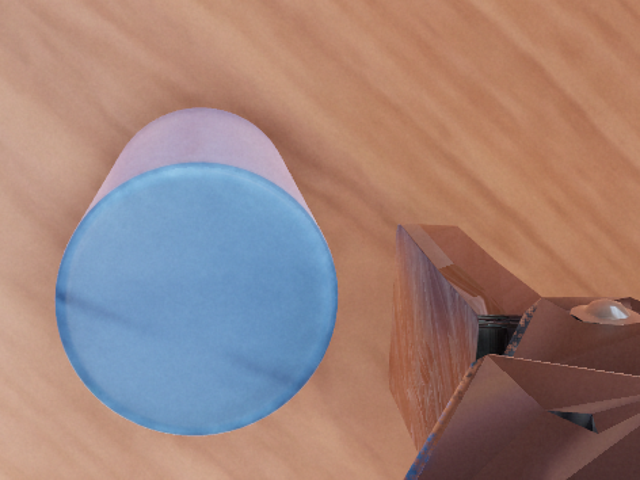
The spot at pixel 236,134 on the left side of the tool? no
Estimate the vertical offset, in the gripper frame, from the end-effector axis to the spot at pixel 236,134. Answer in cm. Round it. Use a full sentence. For the arm to point straight at the spot at pixel 236,134, its up/down shift in the gripper frame is 2 centimeters up.
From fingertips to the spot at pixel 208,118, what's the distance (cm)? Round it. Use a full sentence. Distance from the claw tips to the spot at pixel 208,118 is estimated at 3 centimeters.
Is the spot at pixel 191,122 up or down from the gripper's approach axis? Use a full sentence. In the gripper frame, the vertical direction toward the spot at pixel 191,122 is up.
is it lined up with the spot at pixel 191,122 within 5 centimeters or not yes
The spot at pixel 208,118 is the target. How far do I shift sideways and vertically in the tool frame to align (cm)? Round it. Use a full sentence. To center the spot at pixel 208,118 on the tool axis, the gripper moves 1 centimeter to the right and 2 centimeters up.
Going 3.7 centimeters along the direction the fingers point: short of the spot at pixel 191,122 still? no
